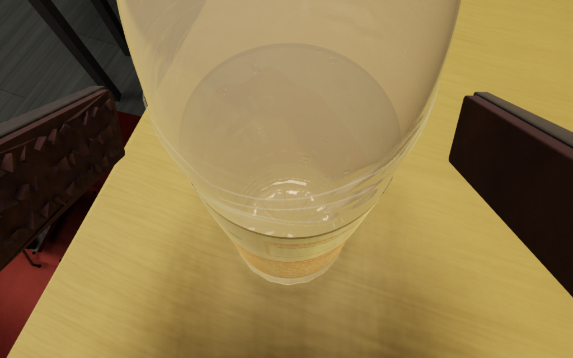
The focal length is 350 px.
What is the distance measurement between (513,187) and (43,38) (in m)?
1.59

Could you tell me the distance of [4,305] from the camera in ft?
2.19

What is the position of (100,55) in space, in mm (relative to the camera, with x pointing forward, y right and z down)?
(1221, -657, -436)

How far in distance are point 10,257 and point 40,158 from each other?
0.02m

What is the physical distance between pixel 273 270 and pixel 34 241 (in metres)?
0.69

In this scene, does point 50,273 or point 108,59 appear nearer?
point 50,273

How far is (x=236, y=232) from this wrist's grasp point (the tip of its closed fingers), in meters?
0.03

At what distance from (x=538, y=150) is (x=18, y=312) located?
0.86m

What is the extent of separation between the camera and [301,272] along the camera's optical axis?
0.508 feet

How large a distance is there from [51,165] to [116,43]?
138.6cm

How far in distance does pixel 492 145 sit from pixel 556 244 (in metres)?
0.03

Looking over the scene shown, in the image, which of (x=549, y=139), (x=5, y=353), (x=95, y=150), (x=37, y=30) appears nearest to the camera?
(x=549, y=139)

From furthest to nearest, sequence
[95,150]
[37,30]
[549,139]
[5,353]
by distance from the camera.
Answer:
1. [37,30]
2. [5,353]
3. [95,150]
4. [549,139]

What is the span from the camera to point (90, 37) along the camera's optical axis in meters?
1.25

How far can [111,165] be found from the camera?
0.309ft

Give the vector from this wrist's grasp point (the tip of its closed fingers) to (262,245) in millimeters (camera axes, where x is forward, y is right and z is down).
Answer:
(4, -7, 34)

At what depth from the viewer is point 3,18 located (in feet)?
4.23

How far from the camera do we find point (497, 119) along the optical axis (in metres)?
0.08

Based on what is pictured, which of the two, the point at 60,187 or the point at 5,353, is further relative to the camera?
the point at 5,353

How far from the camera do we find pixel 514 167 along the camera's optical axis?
0.07 meters

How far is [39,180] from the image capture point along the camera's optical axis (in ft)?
0.22

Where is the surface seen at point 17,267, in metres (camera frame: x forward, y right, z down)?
(0.695, -0.541, 0.177)

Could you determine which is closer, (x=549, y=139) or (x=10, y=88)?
(x=549, y=139)

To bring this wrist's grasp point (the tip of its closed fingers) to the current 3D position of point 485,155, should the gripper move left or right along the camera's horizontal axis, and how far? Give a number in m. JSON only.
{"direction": "right", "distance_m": 0.046}

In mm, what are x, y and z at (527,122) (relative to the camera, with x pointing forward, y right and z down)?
(71, 49, -12)

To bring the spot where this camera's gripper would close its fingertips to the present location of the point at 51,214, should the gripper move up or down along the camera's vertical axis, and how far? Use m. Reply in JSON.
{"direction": "down", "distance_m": 0.022}

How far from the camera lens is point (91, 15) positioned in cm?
129.2
